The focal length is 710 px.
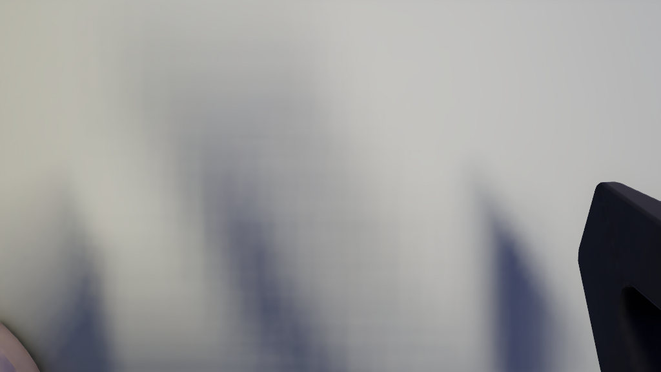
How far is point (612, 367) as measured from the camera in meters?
0.091

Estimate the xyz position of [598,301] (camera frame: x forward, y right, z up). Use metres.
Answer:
(0.096, 0.036, -0.016)

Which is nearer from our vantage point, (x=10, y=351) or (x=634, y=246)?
(x=634, y=246)

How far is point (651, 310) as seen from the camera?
8.9 cm

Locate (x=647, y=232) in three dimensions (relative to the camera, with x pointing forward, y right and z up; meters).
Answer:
(0.081, 0.036, -0.005)

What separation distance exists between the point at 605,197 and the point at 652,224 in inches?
0.55

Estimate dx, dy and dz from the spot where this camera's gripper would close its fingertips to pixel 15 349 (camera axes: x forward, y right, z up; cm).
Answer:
(6.6, -6.6, -3.3)

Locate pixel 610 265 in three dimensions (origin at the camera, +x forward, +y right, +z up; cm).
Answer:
(9.2, 3.6, -1.0)

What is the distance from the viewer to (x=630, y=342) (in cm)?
8.7

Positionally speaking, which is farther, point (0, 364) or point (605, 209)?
point (0, 364)

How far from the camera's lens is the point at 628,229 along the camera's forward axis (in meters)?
0.086

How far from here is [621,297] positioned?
8.9 centimetres

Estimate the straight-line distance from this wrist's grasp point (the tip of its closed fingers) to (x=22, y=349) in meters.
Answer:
0.100

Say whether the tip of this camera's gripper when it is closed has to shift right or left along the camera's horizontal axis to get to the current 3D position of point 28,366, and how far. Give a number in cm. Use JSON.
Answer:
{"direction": "left", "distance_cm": 6.3}

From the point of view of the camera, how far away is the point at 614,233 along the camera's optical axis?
90mm

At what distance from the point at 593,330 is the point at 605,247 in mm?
12

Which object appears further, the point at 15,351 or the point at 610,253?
the point at 15,351

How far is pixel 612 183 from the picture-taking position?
0.308 ft

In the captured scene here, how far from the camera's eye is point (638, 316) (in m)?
0.089

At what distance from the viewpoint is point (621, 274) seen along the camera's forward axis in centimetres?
8.8

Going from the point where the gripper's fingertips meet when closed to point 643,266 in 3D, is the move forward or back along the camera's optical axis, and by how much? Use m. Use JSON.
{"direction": "back", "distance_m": 0.019}
